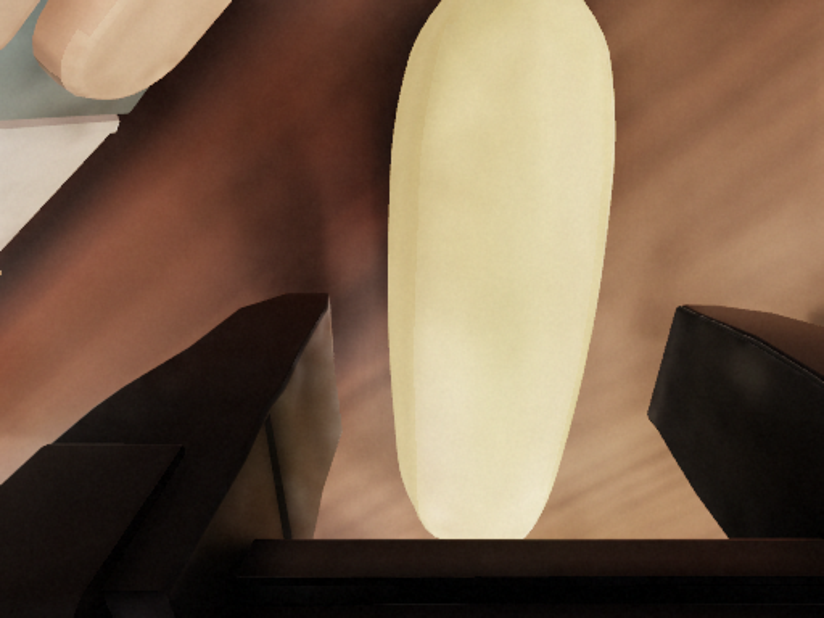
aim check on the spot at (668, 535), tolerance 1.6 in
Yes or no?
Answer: no
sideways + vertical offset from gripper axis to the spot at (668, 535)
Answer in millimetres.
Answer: It's 49 mm to the right and 59 mm down.
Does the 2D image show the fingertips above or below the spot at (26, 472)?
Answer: The fingertips appear above the spot at (26, 472) in the 2D image.
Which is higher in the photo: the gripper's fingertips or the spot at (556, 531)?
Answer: In the photo, the gripper's fingertips appear higher than the spot at (556, 531).
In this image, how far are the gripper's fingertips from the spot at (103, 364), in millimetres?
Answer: I estimate 77 mm.
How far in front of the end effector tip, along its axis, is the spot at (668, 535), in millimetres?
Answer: Roughly 12 mm ahead of the tips.
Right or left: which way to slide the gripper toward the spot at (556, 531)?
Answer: Right, as far as I can tell.
